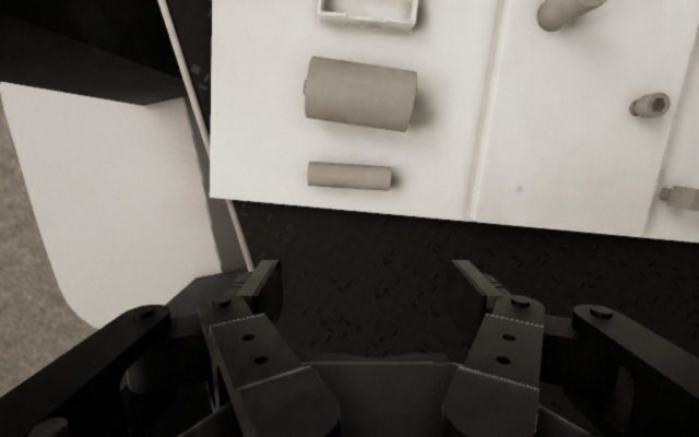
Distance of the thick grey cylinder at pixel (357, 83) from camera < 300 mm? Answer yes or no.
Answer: Yes.
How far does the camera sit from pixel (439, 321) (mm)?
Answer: 260
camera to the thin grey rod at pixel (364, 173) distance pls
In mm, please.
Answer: 217
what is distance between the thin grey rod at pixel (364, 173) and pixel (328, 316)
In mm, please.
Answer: 108
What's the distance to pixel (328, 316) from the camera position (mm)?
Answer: 259
